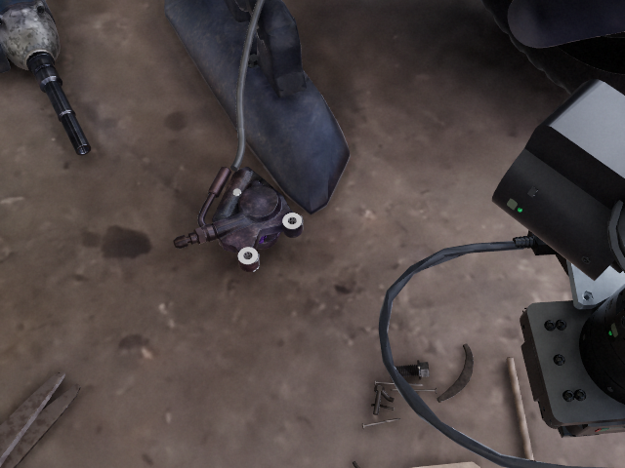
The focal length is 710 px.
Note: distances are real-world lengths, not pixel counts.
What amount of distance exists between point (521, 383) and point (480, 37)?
1.165 feet

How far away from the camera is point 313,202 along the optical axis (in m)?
0.581

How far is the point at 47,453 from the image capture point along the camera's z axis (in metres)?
0.486

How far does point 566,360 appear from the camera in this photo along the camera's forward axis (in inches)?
14.40

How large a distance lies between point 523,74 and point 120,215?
0.393 m

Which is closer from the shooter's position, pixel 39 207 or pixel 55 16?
pixel 39 207

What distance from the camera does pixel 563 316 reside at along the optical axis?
14.87 inches

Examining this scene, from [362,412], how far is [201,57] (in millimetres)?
362

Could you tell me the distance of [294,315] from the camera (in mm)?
538

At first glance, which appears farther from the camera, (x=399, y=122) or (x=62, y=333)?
(x=399, y=122)

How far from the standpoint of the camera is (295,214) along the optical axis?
1.737ft

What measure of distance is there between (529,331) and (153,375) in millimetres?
275

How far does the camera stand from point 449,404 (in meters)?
0.500

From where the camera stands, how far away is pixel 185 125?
0.640 m

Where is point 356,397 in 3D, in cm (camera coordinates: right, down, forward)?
(3.2, 11.7, 50.3)

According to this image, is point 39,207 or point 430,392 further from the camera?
point 39,207

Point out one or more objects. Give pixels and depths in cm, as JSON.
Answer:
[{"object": "dark curved strip", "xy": [469, 357], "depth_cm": 51.4}, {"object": "brake caliper", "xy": [242, 222], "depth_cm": 52.4}, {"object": "grey brake hose", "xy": [245, 57], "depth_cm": 55.0}, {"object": "cordless impact wrench", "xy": [39, 37], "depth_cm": 63.9}, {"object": "thin wooden stick", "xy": [520, 409], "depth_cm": 49.1}, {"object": "dark metal scrap", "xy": [379, 389], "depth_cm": 49.9}]

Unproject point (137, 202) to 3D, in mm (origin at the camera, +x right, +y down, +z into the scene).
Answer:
(-148, -27, 596)
